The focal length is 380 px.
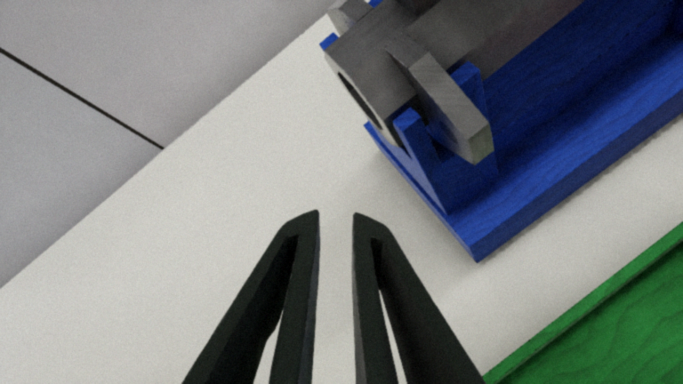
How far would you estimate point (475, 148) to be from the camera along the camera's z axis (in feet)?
0.374

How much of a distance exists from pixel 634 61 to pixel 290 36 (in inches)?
10.10

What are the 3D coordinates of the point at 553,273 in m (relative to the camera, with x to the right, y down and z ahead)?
(0.101, 0.039, 0.180)

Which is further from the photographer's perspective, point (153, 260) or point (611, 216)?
point (153, 260)

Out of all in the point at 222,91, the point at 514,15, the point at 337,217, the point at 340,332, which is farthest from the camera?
the point at 222,91

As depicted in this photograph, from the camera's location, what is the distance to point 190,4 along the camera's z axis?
284 millimetres

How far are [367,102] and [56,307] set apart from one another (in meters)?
0.349

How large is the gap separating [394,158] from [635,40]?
0.118 m

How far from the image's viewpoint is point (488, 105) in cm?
17.4

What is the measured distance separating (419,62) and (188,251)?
0.239 m

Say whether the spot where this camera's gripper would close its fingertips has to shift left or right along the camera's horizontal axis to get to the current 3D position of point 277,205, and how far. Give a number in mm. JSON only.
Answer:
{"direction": "left", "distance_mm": 44}

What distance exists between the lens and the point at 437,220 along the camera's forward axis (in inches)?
8.47

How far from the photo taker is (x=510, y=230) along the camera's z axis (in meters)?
0.183

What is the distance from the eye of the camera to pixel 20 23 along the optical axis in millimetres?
245

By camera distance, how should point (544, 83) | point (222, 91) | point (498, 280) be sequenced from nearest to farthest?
point (544, 83) < point (498, 280) < point (222, 91)

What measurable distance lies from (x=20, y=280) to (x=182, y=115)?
0.745 ft

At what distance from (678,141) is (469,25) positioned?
13.8cm

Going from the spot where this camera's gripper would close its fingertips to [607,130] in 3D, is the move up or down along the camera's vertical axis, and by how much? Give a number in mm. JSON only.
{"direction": "up", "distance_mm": 37}

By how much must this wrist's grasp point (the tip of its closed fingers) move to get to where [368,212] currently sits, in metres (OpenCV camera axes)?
(0.017, 0.004, 0.153)

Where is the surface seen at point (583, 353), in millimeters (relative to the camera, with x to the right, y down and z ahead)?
(102, 68, 159)

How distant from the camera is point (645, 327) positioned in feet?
0.506

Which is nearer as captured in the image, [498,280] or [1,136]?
[498,280]

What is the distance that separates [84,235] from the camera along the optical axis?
0.352m

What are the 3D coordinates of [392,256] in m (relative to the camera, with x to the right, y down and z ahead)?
(0.009, 0.011, 0.065)

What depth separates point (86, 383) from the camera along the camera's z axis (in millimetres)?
276

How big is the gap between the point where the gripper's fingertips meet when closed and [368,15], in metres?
0.083

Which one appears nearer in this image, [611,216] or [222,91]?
[611,216]
